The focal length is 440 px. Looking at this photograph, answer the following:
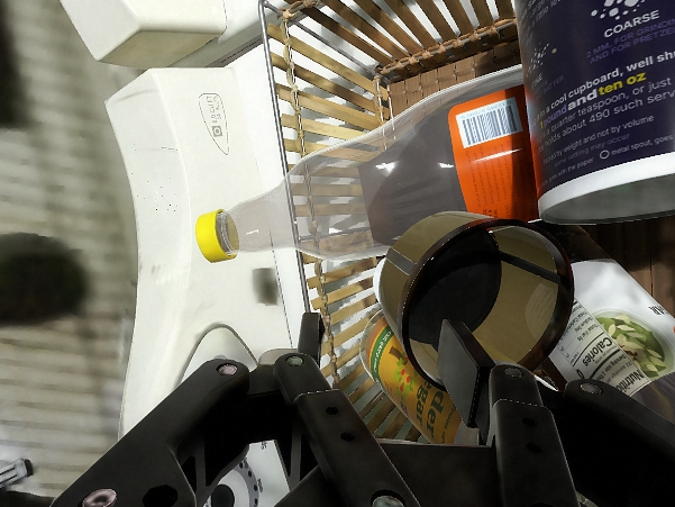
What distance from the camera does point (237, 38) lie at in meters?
0.456

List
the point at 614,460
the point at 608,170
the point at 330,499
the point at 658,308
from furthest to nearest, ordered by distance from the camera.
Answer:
the point at 658,308
the point at 608,170
the point at 614,460
the point at 330,499

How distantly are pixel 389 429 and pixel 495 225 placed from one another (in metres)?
0.191

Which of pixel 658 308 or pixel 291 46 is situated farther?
pixel 291 46

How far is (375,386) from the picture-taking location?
1.375 feet

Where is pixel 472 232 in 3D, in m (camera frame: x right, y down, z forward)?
(0.058, -0.009, 0.197)

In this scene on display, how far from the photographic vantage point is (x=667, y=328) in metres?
0.220

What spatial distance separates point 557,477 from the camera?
0.264 feet

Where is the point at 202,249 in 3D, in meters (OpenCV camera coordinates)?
(-0.090, -0.003, 0.285)

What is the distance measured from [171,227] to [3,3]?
19.06 inches

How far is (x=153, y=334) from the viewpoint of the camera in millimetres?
440

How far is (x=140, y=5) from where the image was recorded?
0.403 m

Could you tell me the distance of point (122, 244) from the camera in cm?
69.4

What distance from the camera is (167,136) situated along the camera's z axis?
42.5cm

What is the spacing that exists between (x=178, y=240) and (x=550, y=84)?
35.7 cm

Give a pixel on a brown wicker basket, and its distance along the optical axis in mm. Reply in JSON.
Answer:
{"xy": [465, 69], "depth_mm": 318}

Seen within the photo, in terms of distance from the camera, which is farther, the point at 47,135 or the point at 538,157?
the point at 47,135

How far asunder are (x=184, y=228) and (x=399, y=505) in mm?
399
